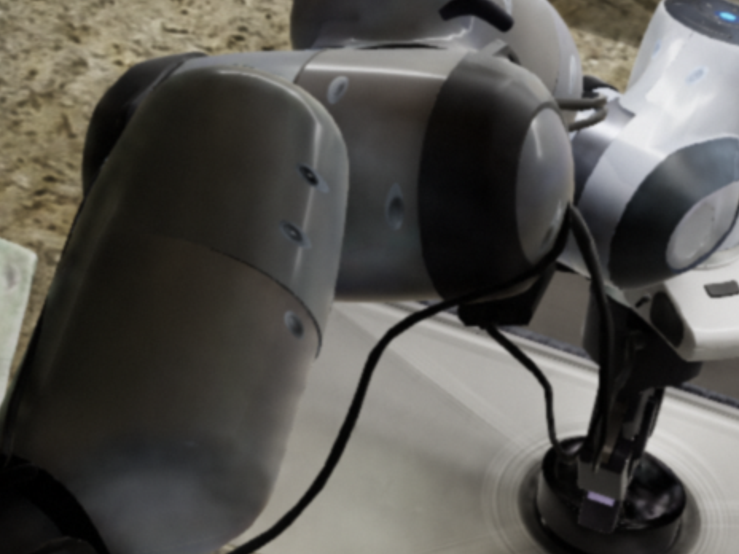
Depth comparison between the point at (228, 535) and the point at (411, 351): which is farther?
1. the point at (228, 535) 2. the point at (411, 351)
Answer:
2
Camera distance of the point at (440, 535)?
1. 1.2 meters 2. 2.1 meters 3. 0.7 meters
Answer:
2
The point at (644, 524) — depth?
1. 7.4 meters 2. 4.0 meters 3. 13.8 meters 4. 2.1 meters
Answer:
4
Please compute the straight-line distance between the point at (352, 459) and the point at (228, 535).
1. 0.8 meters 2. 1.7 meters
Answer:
1
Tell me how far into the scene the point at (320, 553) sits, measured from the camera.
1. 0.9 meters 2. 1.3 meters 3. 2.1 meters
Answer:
3
